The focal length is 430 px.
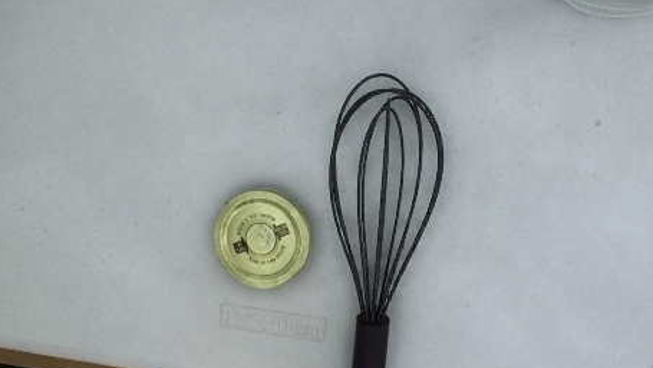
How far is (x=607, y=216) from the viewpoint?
9.34 inches

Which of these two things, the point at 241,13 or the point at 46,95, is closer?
the point at 241,13

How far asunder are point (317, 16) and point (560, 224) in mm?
200

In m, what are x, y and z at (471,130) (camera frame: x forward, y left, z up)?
(0.258, -0.091, 0.033)

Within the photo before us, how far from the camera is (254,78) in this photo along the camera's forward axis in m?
0.295

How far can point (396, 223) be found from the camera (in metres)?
0.269

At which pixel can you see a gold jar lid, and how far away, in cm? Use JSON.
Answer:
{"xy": [271, 236], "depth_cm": 28.6}

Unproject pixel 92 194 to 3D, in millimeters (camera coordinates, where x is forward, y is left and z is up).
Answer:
(332, 160, -10)

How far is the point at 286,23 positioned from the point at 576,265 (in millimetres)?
238

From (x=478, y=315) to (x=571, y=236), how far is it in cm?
7.7

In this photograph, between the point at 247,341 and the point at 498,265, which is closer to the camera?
the point at 498,265

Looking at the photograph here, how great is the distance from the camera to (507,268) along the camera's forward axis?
255 millimetres

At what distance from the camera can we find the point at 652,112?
0.751 feet

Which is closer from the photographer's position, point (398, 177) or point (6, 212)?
point (398, 177)

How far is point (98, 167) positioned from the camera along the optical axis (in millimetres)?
330

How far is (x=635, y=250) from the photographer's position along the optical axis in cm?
23.3

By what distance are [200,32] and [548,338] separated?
0.300 meters

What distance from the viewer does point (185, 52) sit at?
30.8 cm
